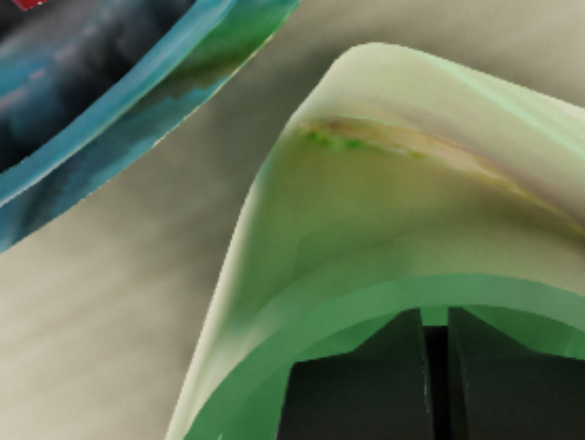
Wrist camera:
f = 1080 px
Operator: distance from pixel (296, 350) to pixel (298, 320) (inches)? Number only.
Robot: 0.1
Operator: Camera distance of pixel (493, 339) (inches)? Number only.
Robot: 4.3
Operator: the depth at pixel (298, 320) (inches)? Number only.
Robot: 3.3
